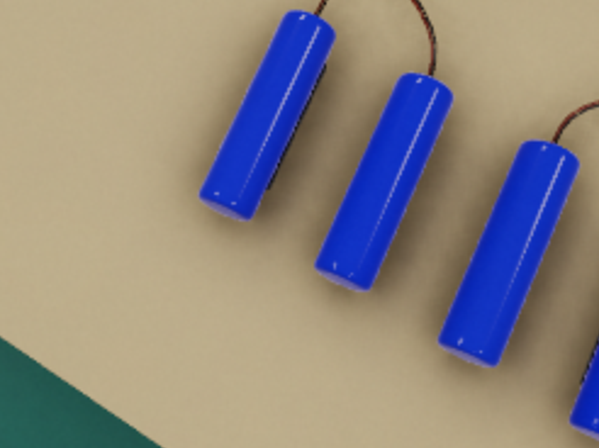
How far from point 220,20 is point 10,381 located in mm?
134

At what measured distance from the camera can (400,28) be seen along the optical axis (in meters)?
0.332

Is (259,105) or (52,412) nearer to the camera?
(259,105)

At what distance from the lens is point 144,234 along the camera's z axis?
319 mm

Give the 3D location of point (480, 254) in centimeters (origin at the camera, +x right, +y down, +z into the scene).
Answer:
(5.0, 0.8, 29.5)

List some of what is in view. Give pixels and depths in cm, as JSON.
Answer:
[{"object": "blue battery", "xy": [286, 108], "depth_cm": 30.7}]

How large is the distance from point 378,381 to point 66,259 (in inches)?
3.99

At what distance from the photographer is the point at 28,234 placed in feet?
1.054

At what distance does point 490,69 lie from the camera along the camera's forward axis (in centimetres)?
32.7

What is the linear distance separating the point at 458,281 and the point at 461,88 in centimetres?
6.0

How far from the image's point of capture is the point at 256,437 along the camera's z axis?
0.304 m

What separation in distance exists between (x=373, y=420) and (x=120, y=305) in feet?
0.270

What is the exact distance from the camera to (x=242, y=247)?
317 millimetres

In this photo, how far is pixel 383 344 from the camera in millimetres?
308

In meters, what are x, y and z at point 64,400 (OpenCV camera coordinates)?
(-0.075, 0.056, 0.328)

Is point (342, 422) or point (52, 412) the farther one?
point (52, 412)

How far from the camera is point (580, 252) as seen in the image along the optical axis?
0.312 m

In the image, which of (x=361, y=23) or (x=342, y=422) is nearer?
(x=342, y=422)
